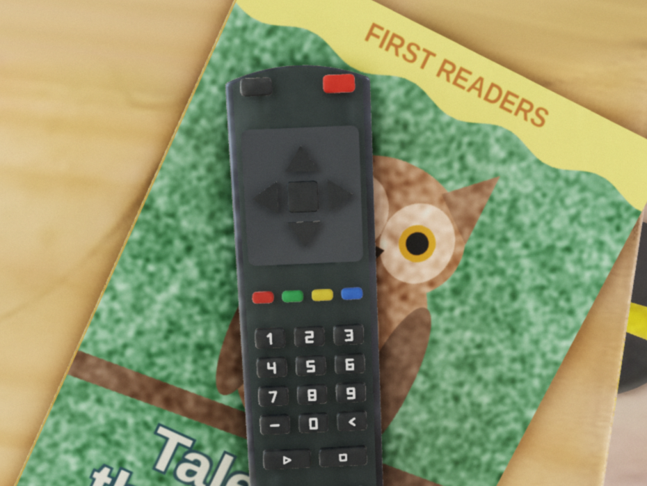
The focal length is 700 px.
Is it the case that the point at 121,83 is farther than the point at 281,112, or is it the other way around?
the point at 121,83

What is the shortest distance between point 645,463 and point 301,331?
1.23 meters

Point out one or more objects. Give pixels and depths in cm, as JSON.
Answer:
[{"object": "black remote control", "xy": [300, 409], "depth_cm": 18.8}]

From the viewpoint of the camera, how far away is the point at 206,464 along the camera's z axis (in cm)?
20.5

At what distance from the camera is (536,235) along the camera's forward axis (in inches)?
7.83

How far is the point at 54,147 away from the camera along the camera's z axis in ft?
0.67

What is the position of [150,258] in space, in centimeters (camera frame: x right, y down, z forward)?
(-4.9, 0.4, 19.9)

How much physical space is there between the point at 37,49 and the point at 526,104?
5.47 inches

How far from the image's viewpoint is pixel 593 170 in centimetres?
19.7

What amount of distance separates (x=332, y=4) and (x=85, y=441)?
14.3cm

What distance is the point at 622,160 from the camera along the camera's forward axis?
19.7 cm

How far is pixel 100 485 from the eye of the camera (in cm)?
20.6

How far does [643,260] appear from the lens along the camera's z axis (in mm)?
1133

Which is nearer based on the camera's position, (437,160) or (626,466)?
(437,160)

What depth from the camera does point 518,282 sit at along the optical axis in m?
0.20

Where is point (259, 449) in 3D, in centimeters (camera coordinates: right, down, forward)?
(-1.8, 5.6, 19.0)

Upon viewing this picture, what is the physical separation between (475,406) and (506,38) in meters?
0.11
